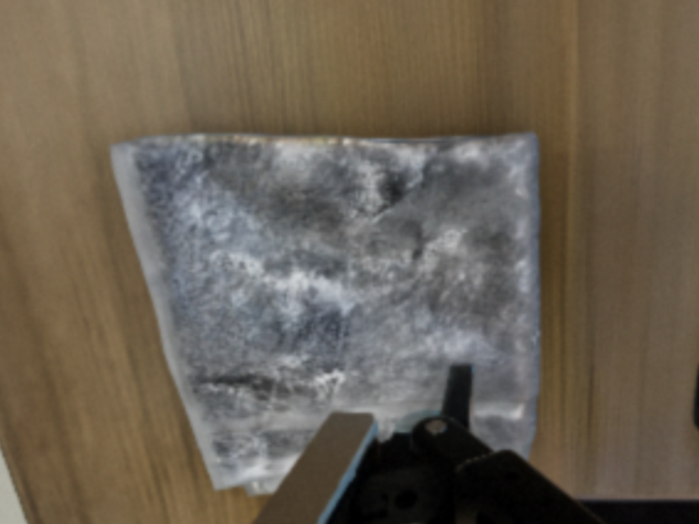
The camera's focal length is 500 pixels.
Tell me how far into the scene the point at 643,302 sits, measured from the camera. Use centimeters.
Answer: 25.2 centimeters
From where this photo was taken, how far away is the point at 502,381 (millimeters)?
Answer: 239 millimeters
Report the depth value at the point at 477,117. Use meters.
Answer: 0.243 meters
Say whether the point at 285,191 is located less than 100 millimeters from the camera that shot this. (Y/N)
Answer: N
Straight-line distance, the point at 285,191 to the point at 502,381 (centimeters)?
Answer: 13.5 centimeters
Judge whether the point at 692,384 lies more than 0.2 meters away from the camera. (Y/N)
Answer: Y
